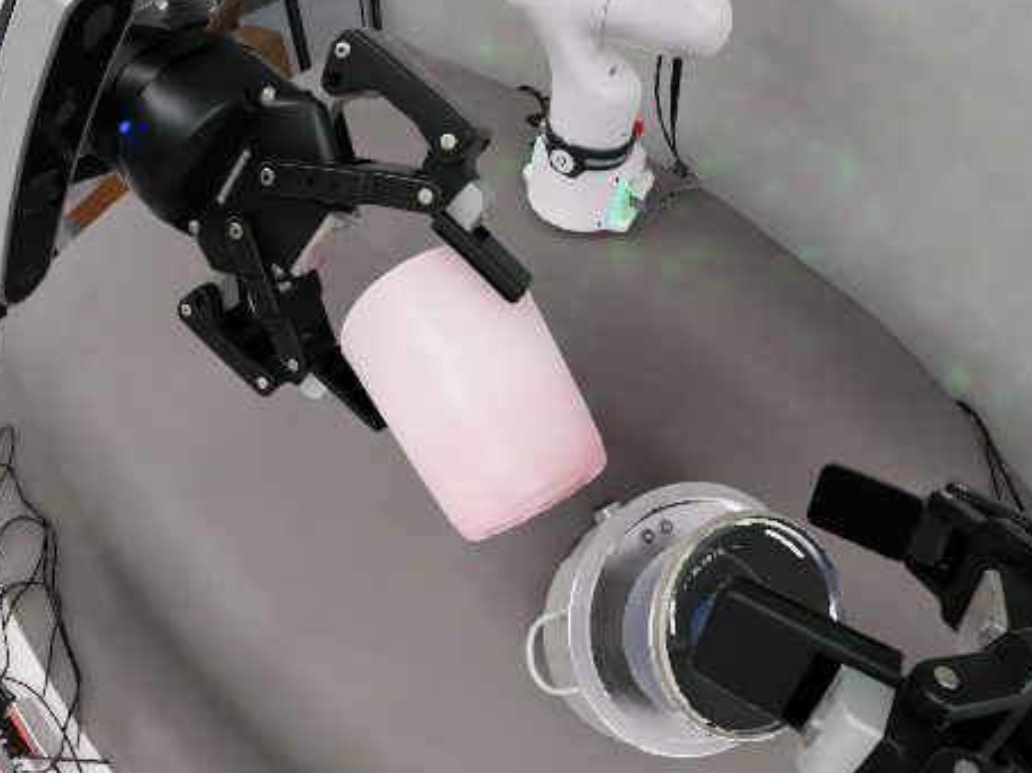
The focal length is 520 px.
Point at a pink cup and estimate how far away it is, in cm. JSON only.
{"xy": [483, 424], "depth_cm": 15.5}
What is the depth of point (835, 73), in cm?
46.5
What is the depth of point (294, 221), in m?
0.17
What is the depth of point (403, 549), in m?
0.55
